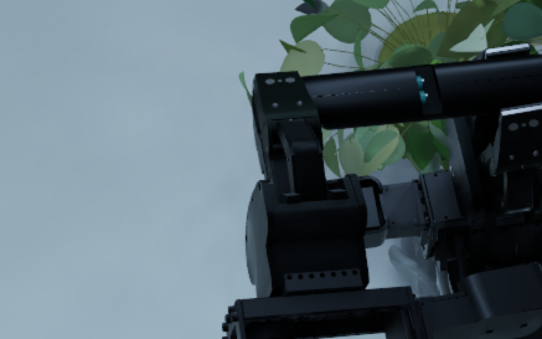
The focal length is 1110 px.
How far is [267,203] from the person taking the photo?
59.5 centimetres

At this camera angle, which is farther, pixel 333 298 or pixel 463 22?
pixel 463 22

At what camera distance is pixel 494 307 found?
0.61 meters

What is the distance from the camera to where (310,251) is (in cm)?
60.6

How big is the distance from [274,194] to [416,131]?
0.64m

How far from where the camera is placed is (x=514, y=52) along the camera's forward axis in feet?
2.29

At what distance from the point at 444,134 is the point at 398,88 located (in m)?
0.49

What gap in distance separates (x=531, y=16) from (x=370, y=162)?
0.718ft

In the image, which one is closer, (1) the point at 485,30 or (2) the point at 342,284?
(2) the point at 342,284

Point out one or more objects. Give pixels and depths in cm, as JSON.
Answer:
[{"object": "black remote control", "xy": [350, 91], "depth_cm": 67.8}]

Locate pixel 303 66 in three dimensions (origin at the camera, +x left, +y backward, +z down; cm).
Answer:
(-3.5, -122.4, -11.3)

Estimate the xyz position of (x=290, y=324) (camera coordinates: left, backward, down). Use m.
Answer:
(-0.011, -0.625, 0.087)

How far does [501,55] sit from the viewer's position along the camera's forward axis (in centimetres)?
69.9

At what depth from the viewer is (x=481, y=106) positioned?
68.0 centimetres

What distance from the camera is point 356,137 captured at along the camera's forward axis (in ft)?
3.89

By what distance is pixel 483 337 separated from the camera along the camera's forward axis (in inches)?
24.90

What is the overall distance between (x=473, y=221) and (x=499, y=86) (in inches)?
4.70

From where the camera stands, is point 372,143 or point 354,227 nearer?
point 354,227
